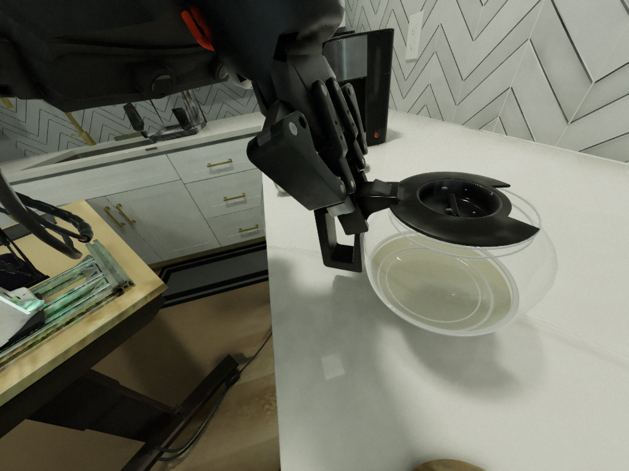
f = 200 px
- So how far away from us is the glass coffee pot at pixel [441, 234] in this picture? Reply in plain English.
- It's about 11.7 centimetres away.
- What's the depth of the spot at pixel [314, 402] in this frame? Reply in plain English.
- It's roughly 16.2 centimetres from the lens.
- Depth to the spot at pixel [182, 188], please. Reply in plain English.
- I'd estimate 128.9 centimetres.
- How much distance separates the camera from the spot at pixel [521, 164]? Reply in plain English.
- Close to 40.3 centimetres.
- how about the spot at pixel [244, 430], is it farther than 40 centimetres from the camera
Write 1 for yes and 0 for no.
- 1
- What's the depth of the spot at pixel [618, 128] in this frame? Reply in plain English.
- 35.1 centimetres.
